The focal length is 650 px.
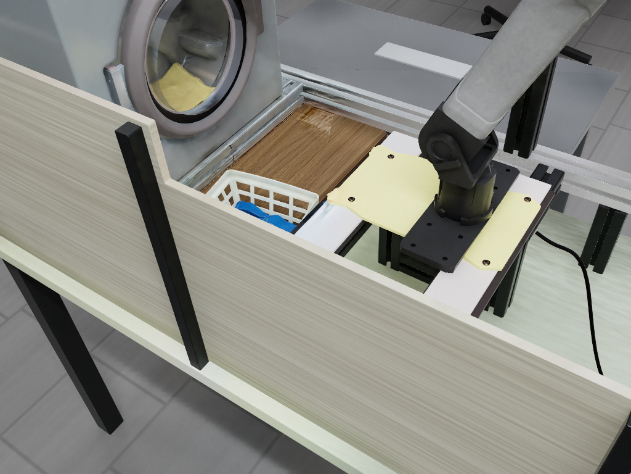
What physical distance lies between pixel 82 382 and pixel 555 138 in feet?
3.799

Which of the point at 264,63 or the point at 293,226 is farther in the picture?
the point at 264,63

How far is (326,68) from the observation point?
147.7 cm

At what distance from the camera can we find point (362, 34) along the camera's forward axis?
5.182ft

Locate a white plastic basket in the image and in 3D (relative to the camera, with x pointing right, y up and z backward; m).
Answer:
(217, 187), at (-0.139, 0.069, -0.912)

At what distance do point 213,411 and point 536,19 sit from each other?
1386mm

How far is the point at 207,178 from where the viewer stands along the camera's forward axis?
99.8 centimetres

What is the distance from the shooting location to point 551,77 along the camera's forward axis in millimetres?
881

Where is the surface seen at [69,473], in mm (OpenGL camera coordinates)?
(-608, -584, -1598)

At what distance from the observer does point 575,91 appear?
1.365 meters

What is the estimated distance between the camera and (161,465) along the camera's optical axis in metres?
1.602

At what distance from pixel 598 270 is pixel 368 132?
1.395 ft

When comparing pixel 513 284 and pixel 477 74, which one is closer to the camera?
pixel 477 74

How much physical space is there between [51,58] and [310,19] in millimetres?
1018

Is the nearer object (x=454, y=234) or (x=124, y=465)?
(x=454, y=234)

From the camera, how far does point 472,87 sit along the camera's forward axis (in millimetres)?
642

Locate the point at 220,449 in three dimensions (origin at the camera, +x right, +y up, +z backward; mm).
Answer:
(-239, -533, -1624)

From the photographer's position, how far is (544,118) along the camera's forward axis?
130.4cm
